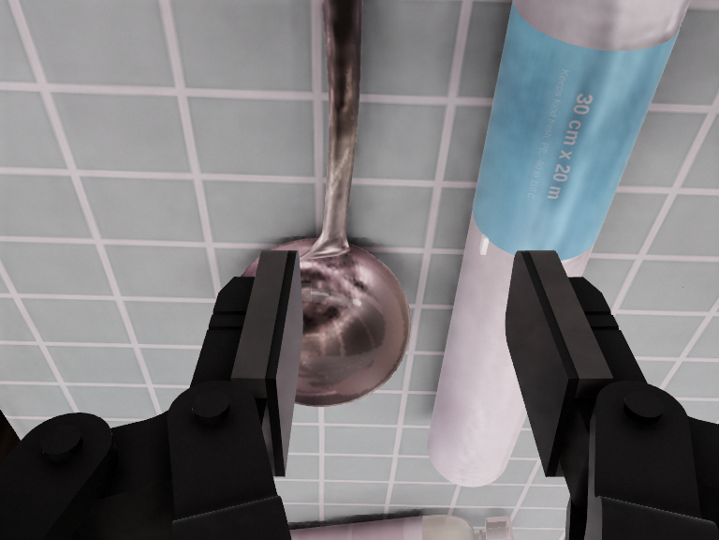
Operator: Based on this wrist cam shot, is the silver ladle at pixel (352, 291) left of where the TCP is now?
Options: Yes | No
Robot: Yes
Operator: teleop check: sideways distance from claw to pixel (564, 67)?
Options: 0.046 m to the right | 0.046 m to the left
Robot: 0.046 m to the right
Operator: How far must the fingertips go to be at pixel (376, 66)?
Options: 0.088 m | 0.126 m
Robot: 0.126 m
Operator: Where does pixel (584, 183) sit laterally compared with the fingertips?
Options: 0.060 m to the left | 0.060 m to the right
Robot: 0.060 m to the right
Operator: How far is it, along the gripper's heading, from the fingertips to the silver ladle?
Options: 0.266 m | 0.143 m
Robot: 0.143 m
